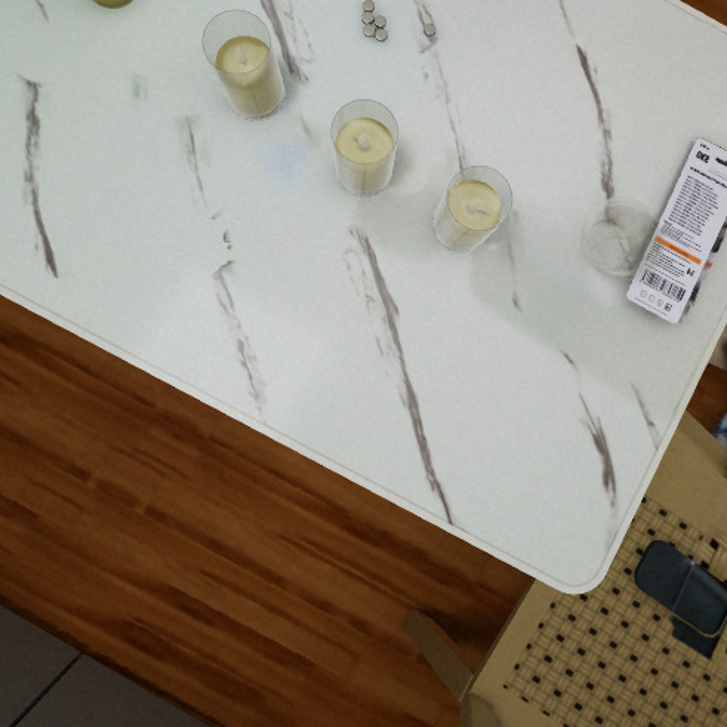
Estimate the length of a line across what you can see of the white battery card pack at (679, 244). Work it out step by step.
Real size: about 17.1 cm
Edges: (650, 310), (724, 149)
Apparent size = sqrt((724 - 650)^2 + (310 - 149)^2) = 177 px
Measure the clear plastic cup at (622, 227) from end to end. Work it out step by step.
Real size: about 7.2 cm
Edges: (622, 197), (622, 279)
Apparent size = 279 - 197 = 82 px
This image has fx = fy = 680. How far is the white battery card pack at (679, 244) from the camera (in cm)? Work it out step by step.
Distance from the camera = focal length * real size / apparent size = 680 * 17.1 / 177 = 65.7 cm
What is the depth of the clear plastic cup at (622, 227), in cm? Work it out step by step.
Distance from the camera = focal length * real size / apparent size = 680 * 7.2 / 82 = 59.7 cm
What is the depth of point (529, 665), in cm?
91.0
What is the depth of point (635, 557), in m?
0.933
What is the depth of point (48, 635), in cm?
118.4
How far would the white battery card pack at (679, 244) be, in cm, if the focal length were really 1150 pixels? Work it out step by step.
Distance from the camera = focal length * real size / apparent size = 1150 * 17.1 / 177 = 111.1 cm
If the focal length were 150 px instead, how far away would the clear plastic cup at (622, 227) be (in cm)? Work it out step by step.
Distance from the camera = focal length * real size / apparent size = 150 * 7.2 / 82 = 13.2 cm
